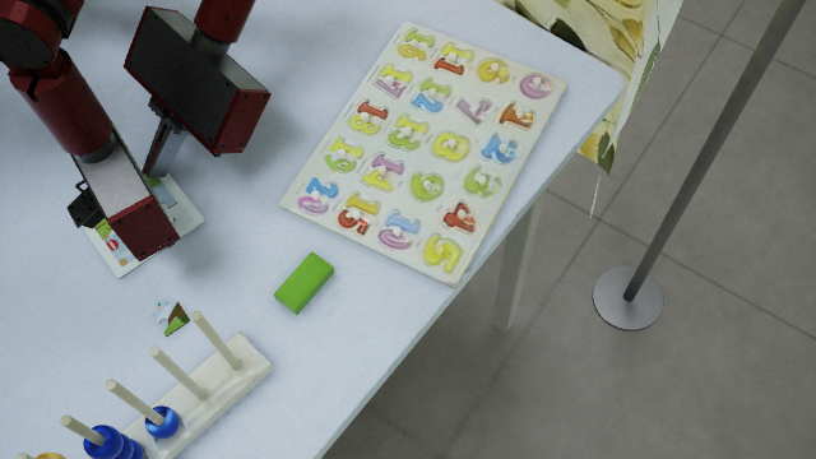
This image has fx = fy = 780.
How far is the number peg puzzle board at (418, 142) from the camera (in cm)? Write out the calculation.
True size ≈ 21.5 cm
Edges: (346, 103), (509, 192)
Size in the image = √((509 - 346)² + (192 - 103)²) = 186 px
Distance from the camera = focal length × true size / size in the image = 780 × 21.5 / 186 = 90.2 cm
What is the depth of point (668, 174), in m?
1.70
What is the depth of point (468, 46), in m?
0.93
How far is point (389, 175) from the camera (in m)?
0.85
